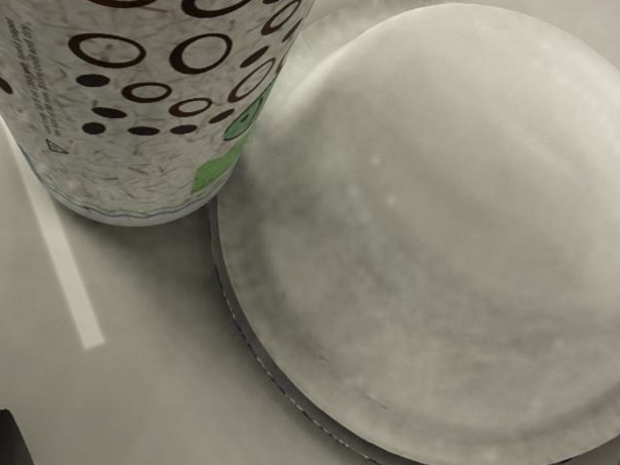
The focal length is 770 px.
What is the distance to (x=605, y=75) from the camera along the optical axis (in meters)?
0.211

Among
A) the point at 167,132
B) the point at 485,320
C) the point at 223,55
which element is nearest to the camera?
the point at 223,55

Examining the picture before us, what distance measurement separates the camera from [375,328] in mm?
185

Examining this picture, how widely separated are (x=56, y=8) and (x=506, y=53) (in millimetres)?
133

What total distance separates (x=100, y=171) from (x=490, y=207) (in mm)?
92

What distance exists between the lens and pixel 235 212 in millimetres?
215

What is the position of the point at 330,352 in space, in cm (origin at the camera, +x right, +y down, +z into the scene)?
(0.5, 3.1, 19.8)

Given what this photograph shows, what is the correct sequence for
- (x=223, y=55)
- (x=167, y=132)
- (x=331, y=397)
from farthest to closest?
(x=331, y=397) → (x=167, y=132) → (x=223, y=55)

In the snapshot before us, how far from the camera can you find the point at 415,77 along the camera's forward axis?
7.82 inches

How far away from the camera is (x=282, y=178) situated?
20.2cm

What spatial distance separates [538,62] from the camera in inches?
8.24

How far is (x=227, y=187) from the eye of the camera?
0.217 m

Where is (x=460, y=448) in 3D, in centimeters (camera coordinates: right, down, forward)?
(3.9, 5.6, 19.9)

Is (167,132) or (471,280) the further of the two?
(471,280)

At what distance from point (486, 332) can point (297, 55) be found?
0.356 ft

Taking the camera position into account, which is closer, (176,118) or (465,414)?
(176,118)

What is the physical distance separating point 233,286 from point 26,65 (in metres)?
0.089

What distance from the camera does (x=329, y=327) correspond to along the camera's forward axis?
0.638 feet

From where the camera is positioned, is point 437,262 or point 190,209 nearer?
point 437,262

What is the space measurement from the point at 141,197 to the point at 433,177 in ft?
0.233

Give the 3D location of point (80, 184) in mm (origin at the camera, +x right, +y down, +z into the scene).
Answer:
(-53, -11, 179)

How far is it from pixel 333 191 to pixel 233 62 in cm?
5.8

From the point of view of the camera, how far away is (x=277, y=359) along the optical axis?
198 millimetres
